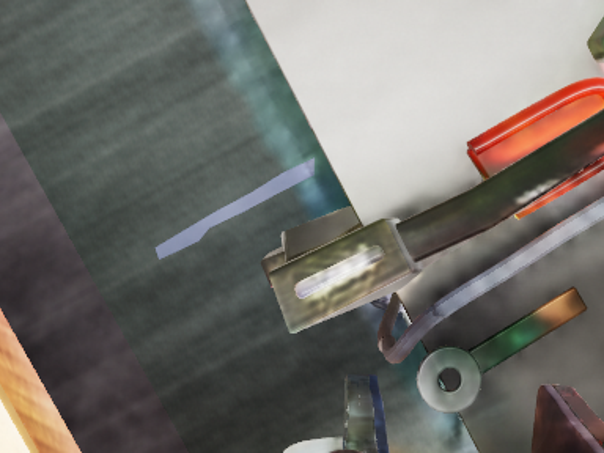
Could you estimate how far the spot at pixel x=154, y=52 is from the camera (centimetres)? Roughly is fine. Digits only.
106

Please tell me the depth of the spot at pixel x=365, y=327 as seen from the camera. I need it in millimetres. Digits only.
1067

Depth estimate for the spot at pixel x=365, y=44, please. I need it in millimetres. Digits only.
219

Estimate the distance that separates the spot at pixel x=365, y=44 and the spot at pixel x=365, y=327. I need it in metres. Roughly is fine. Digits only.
0.87

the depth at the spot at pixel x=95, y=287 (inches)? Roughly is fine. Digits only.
42

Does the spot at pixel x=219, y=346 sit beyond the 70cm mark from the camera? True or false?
True.

